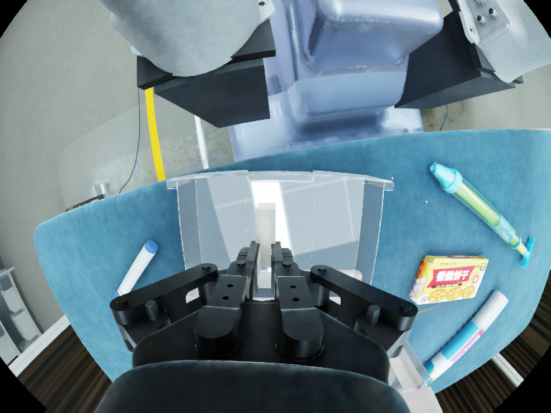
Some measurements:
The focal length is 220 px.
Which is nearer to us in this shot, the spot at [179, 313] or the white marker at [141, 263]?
spot at [179, 313]
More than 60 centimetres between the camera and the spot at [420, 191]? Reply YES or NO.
NO
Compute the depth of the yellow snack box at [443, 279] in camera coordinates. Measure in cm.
24.9
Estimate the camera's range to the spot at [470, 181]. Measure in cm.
24.2
